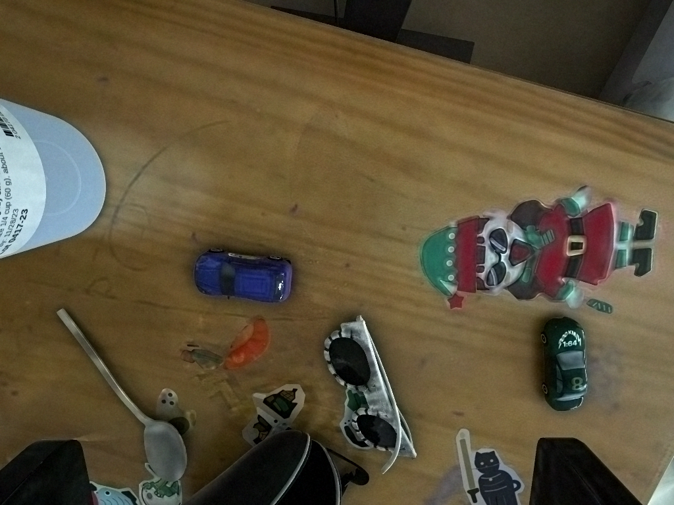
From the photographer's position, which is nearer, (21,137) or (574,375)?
(21,137)

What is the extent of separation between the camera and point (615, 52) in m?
1.055

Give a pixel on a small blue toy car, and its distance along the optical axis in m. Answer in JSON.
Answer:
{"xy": [255, 281], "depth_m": 0.228}

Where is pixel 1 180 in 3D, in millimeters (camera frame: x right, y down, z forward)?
(-157, -34, 157)

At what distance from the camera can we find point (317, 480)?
286 millimetres

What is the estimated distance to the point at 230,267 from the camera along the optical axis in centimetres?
22.8

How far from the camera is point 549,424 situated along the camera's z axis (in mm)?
273

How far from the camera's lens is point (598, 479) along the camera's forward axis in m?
0.052

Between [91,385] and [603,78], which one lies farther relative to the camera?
[603,78]

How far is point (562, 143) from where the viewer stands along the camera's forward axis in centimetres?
22.9

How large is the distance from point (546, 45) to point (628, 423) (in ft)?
3.906

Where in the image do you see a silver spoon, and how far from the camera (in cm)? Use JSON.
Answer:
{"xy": [164, 464], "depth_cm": 27.3}

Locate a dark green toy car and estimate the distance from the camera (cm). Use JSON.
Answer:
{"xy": [570, 338], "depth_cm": 24.2}

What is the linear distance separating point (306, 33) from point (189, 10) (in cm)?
7.6

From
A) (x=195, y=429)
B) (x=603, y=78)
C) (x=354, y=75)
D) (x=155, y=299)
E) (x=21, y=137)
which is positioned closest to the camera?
(x=21, y=137)

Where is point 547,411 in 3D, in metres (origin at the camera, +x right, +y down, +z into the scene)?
(0.169, 0.129, 0.271)

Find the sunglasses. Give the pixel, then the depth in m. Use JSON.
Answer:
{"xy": [347, 360], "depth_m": 0.248}

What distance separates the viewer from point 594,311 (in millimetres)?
253

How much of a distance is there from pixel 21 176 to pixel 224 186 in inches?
4.14

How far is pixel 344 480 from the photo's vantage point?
11.00 inches

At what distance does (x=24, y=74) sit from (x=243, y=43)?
149 mm
